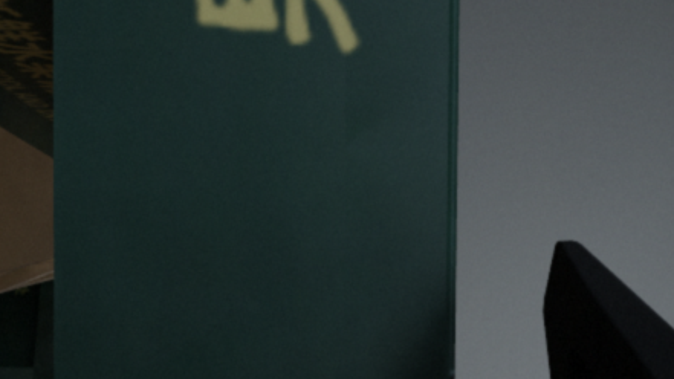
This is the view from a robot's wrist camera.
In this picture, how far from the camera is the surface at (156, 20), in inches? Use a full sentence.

In this image, the depth of the surface at (156, 20) is roughly 6.0 in.

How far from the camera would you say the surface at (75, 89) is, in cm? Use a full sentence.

The surface at (75, 89) has a depth from the camera of 15.3 cm.

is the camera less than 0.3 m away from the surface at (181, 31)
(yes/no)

yes

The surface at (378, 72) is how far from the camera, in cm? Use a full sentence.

The surface at (378, 72) has a depth from the camera of 15.2 cm.

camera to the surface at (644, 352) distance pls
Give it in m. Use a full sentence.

In this image, the depth of the surface at (644, 352) is roughly 0.099 m.

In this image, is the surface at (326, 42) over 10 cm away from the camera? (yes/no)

yes

